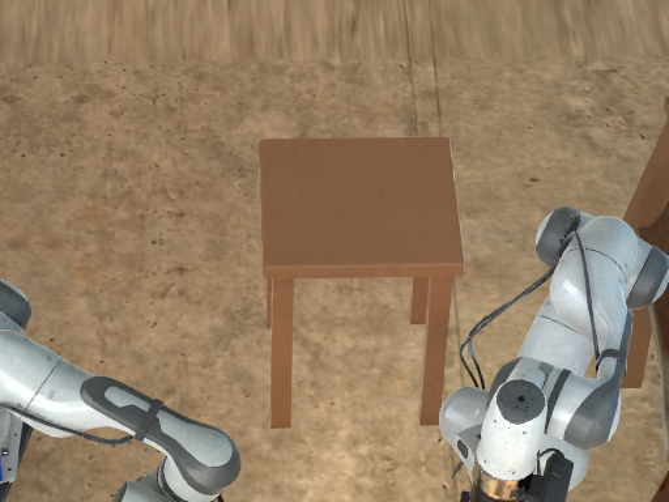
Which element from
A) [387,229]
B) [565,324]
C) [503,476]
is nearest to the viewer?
[503,476]

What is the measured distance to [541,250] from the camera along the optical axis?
3612 millimetres

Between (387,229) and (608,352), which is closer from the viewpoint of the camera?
(608,352)

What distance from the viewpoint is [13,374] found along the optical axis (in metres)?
3.36

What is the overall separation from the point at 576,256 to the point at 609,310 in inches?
4.16

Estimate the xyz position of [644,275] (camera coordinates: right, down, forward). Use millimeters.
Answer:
(484, 38, 3575)

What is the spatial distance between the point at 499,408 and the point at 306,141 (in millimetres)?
974

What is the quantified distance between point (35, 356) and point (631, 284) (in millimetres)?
934

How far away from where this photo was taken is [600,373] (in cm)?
332.8

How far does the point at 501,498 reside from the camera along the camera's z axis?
10.819 feet

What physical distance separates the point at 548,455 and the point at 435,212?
52.5 centimetres

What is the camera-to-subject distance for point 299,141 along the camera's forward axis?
4.04m

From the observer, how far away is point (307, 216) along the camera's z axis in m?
3.90

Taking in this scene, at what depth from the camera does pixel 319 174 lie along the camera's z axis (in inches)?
156.67

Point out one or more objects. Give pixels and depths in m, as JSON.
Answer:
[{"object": "wooden stool", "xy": [303, 225], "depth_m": 3.889}]

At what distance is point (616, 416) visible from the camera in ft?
10.73

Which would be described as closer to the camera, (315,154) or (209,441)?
(209,441)

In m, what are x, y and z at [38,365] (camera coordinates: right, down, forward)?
(-0.435, 0.168, 3.367)
